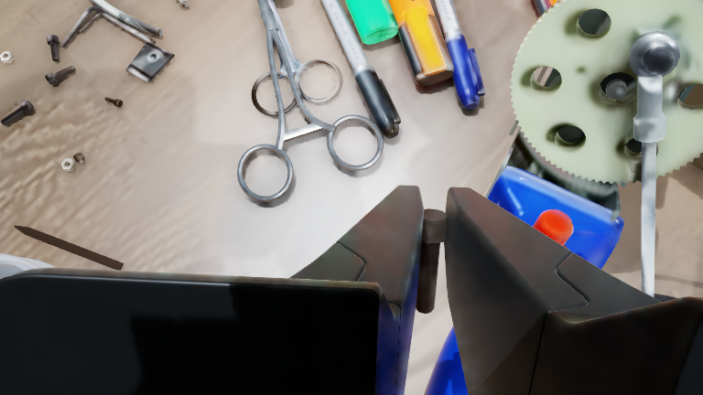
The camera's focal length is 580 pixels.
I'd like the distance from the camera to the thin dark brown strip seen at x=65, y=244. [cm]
32.7 cm
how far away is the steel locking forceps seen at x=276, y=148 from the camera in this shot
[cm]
32.9 cm
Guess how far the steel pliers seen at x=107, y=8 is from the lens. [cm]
36.5 cm
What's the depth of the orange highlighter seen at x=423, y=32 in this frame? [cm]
33.5 cm
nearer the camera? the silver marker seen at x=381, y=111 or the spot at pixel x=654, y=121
The spot at pixel x=654, y=121
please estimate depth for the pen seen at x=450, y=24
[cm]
34.3 cm
